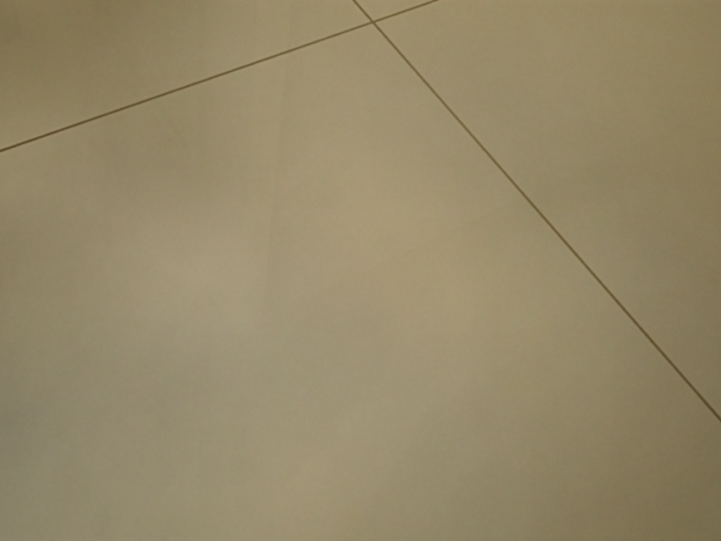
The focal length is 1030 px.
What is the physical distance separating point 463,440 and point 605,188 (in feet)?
0.765

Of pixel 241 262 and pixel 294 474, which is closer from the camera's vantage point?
pixel 294 474

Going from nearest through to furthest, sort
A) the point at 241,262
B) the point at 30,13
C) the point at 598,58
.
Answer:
1. the point at 241,262
2. the point at 30,13
3. the point at 598,58

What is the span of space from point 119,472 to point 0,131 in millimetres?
261

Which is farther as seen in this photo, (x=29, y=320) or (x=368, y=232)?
(x=368, y=232)

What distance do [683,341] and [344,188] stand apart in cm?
24.5

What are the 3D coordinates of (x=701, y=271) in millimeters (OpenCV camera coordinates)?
(232, 1, 695)

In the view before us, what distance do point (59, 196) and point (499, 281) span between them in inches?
11.38

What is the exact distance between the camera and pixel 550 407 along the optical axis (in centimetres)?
61.9

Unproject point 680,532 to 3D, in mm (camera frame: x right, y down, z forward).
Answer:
(182, 150, 583)

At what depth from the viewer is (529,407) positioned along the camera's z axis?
0.617 m

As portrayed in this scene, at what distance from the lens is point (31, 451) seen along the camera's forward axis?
22.11 inches

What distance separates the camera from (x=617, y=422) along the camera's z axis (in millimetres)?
619

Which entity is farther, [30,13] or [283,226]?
[30,13]

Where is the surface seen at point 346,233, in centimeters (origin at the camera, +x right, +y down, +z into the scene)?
(-0.9, -2.4, 67.4)

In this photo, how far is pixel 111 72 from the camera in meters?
0.729

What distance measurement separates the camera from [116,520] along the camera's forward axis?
54.6 centimetres

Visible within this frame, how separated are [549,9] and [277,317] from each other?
37.4cm

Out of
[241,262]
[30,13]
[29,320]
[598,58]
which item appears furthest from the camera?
[598,58]

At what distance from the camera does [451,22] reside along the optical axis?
0.807 metres

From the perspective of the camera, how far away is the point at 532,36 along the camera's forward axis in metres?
0.810

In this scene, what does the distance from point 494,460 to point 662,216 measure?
0.773 feet

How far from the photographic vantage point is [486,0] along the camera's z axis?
32.58 inches
